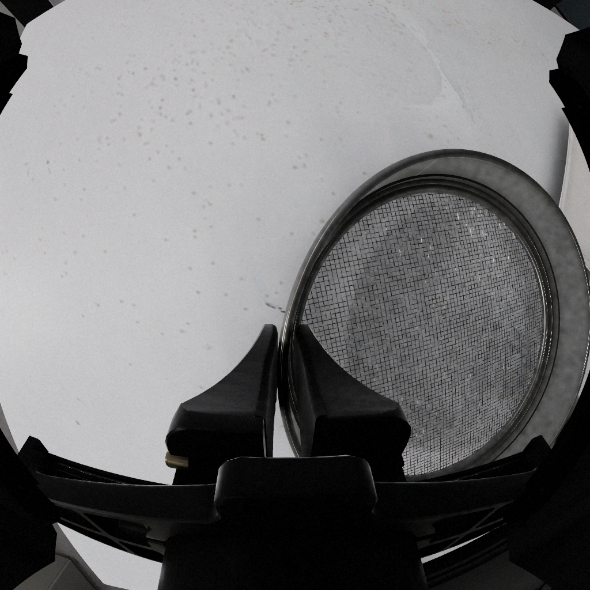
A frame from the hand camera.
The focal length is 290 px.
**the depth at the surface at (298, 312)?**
14.5 centimetres

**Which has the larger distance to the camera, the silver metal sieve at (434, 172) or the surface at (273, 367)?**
the silver metal sieve at (434, 172)

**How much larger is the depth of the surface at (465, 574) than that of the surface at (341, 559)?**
18.9 centimetres

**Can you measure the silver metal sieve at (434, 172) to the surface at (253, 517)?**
16.5 centimetres

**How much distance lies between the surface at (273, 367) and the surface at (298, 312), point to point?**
4.9 centimetres

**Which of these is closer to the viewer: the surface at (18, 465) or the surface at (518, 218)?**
the surface at (18, 465)

